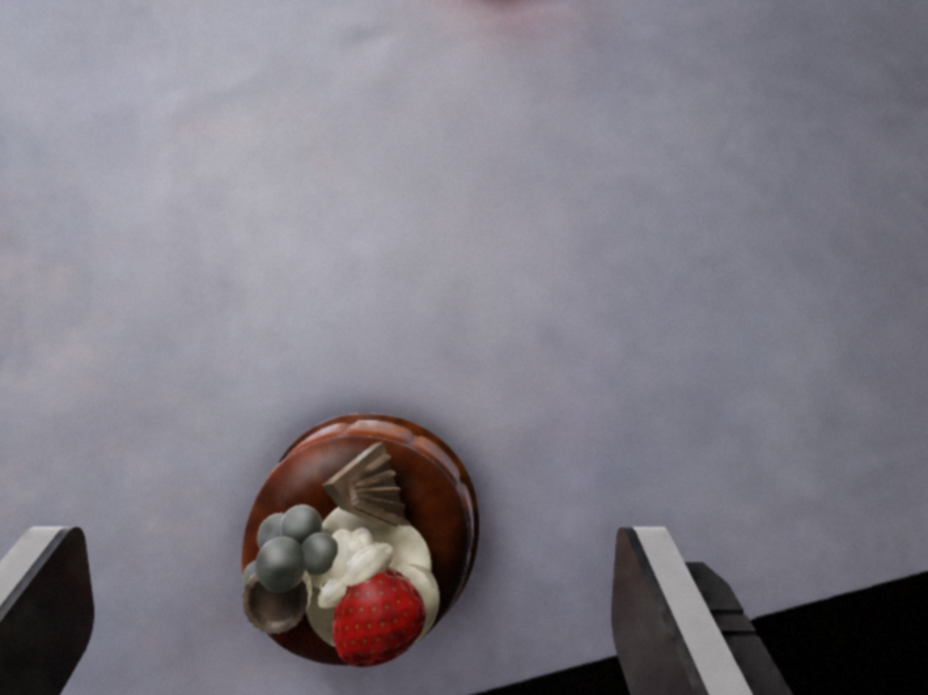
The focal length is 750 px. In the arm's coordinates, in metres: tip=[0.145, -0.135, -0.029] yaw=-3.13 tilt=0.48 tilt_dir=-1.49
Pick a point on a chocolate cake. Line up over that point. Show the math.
Chocolate cake: at (347, 566)
Where the gripper would land: (377, 523)
Gap right in the image ≈ -0.005 m
Gap up in the image ≈ -0.007 m
Image right, in the arm's axes = (cos(yaw), sin(yaw)) = (cos(-3.13), sin(-3.13)) = (-1.000, -0.012)
Image up, in the arm's axes = (-sin(yaw), cos(yaw)) = (0.012, -1.000)
Move = gap right × image right + gap up × image up = -0.005 × (-1.000, -0.012) + (-0.007) × (0.012, -1.000) = (0.005, 0.007) m
Target = tip + move = (0.145, -0.135) + (0.005, 0.007) = (0.150, -0.128) m
Length of the move = √(0.005² + 0.007²) = 0.009 m
Lined up before the move (within 0.02 m)? 0.009 < 0.02, so yes
